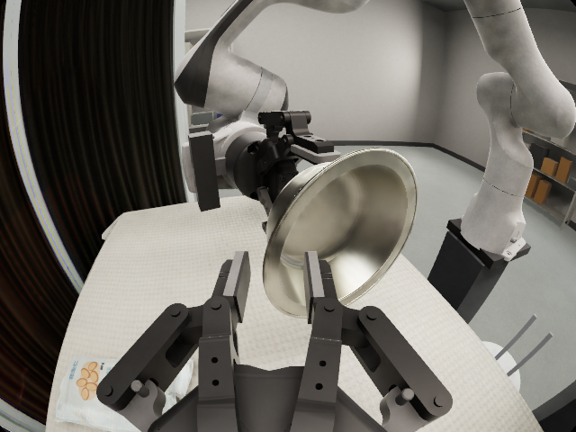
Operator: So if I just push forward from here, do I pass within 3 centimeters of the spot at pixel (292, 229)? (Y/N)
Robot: Y
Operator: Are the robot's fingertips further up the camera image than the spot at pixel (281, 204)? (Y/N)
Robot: N.
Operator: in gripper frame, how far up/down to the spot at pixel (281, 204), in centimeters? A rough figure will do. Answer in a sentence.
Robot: The up/down move of the end effector in its own frame that lines it up with the spot at pixel (281, 204) is 3 centimeters up.
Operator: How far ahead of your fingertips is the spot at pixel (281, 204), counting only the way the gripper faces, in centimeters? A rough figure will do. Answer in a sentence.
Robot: In the pointing direction, the distance still to close between the jaws and the spot at pixel (281, 204) is 2 centimeters.
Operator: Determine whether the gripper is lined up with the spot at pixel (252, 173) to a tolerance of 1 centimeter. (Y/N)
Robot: N
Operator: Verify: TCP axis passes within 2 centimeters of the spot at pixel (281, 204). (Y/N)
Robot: N
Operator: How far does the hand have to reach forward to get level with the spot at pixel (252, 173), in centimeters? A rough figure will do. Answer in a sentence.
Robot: Along where the gripper points, the separation between its tips and the spot at pixel (252, 173) is 15 centimeters.
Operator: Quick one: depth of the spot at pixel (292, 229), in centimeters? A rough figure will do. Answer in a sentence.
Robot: From the lens, the spot at pixel (292, 229) is about 18 centimeters away.
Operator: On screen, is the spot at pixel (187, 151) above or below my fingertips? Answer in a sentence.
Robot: In the image, the spot at pixel (187, 151) is above the fingertips.
